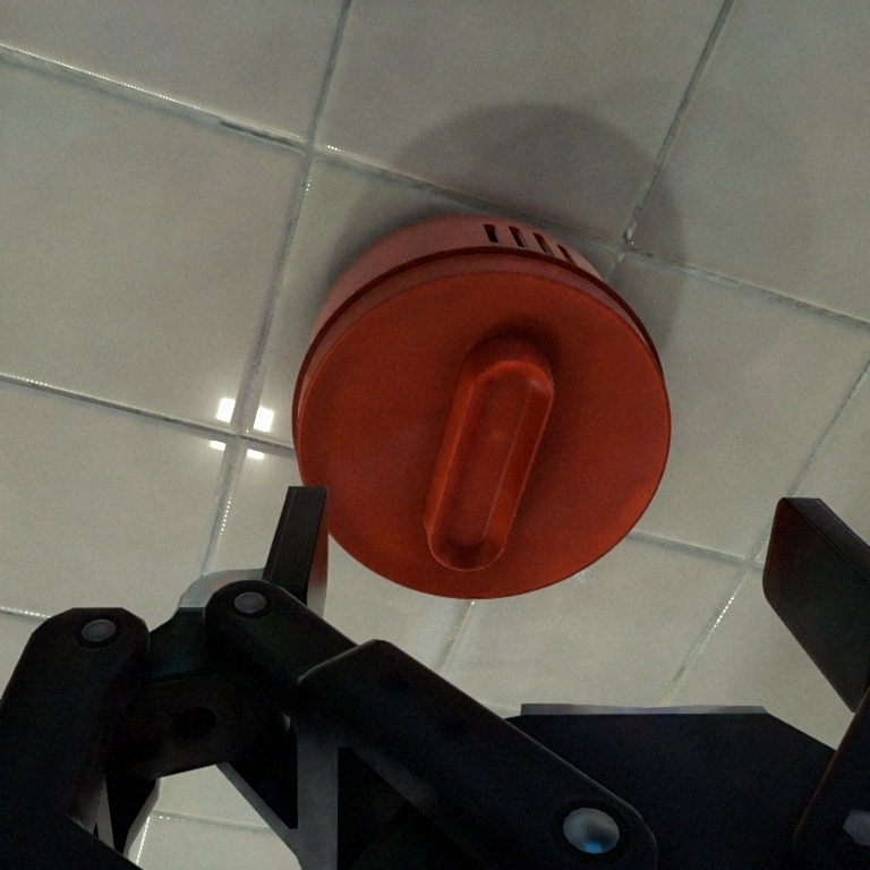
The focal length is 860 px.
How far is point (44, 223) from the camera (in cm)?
28.6
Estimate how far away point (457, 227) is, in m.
0.277
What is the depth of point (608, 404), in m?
0.266
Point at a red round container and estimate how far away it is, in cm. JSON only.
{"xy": [483, 347], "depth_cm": 25.1}
